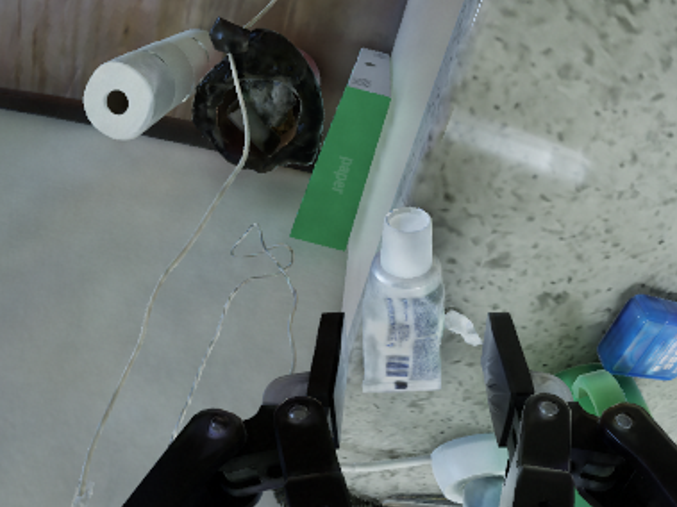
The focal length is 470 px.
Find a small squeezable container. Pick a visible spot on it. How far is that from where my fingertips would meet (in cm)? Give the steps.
Where the fingertips would meet: pixel (415, 332), depth: about 15.0 cm
Small squeezable container: pixel (390, 320), depth: about 18.3 cm
Ahead = object depth - fingertip depth = 18.3 - 15.0 = 3.3 cm
Right of the fingertips: about -0.8 cm
Down from the fingertips: about 0.0 cm
Total distance = sqrt(ahead^2 + right^2 + down^2) = sqrt(3.3^2 + (-0.8)^2 + 0.0^2) = 3.4 cm
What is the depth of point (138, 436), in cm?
40.3
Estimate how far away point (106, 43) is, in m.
0.869
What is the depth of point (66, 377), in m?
0.421
